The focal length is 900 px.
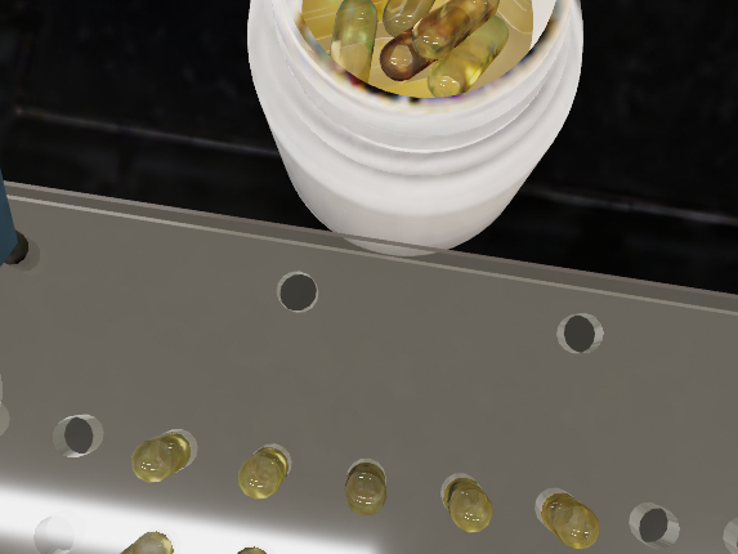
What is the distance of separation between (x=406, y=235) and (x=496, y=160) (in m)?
0.03

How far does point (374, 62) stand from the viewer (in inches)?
5.16

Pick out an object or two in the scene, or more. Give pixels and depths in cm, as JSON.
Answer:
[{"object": "open white bottle", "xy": [441, 152], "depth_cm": 12.2}]

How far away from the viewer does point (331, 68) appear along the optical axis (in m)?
0.11

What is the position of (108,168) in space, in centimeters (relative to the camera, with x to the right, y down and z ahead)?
(-5.3, -2.2, 18.2)

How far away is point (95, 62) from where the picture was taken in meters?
0.18

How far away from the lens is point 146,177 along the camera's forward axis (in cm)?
18.2

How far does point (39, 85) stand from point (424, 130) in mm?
105

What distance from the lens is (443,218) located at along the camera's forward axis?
0.14 metres

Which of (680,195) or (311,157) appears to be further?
(680,195)

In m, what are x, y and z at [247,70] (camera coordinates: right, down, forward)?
(-0.025, -0.042, 0.184)

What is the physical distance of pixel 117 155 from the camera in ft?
0.60

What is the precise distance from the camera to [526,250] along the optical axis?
0.18 meters

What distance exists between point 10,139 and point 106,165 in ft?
0.07

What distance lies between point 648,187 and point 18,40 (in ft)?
0.43

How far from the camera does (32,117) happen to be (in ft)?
0.60
